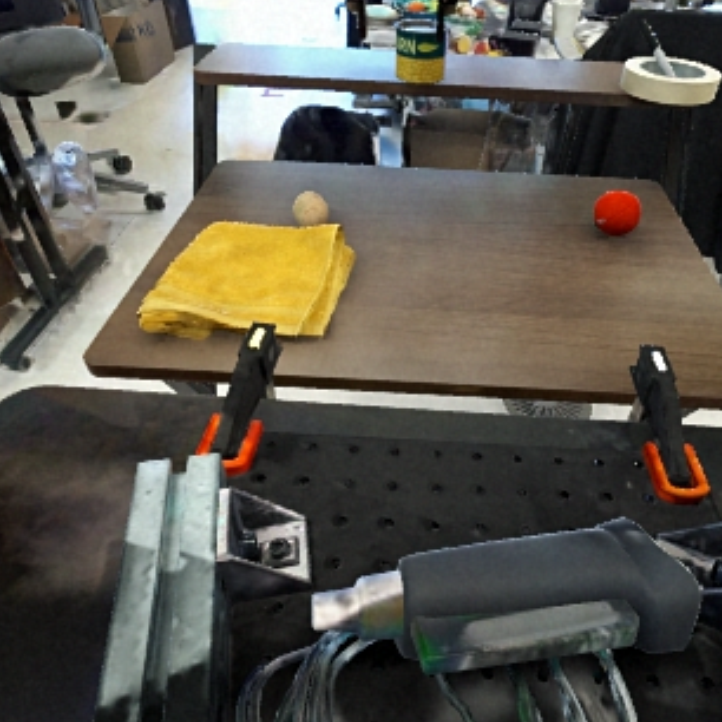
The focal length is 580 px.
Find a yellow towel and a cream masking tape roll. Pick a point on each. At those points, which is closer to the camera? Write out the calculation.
Yellow towel: pixel (286, 286), depth ≈ 59.7 cm
Cream masking tape roll: pixel (694, 90), depth ≈ 67.9 cm
Compare the depths: 59.7 < 67.9
Closer to the camera: yellow towel
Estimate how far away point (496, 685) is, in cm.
25.9
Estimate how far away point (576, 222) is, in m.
0.738
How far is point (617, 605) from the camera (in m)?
0.242
